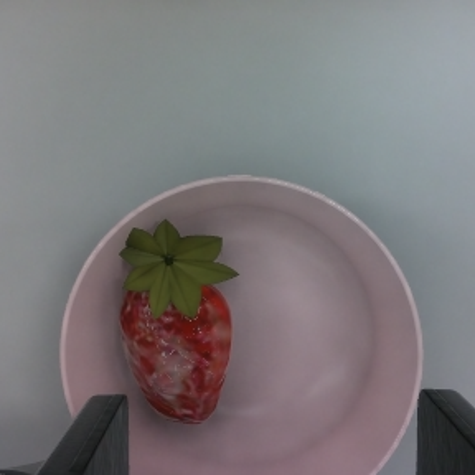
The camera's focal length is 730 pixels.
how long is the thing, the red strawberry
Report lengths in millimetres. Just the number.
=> 70
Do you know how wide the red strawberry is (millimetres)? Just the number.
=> 41
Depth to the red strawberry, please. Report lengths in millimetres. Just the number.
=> 258
